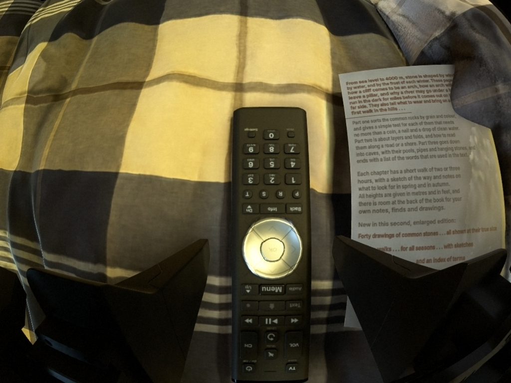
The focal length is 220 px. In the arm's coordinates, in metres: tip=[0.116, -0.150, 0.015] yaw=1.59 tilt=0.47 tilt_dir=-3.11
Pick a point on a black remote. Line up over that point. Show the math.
Black remote: at (262, 183)
Where the gripper would land: (269, 246)
Error right in the image: about -0.003 m
Error up in the image: about 0.037 m
Image right, in the arm's axes = (cos(yaw), sin(yaw)) = (cos(1.59), sin(1.59)) = (-0.019, 1.000)
Image up, in the arm's axes = (-sin(yaw), cos(yaw)) = (-1.000, -0.019)
Move = error right * image right + error up * image up = -0.003 * (-0.019, 1.000) + 0.037 * (-1.000, -0.019) = (-0.037, -0.004) m
Target = tip + move = (0.116, -0.150) + (-0.037, -0.004) = (0.079, -0.154) m
Length of the move = sqrt((-0.037)^2 + (-0.004)^2) = 0.037 m
Lined up to begin with (within 0.02 m)? 0.037 >= 0.02, so no
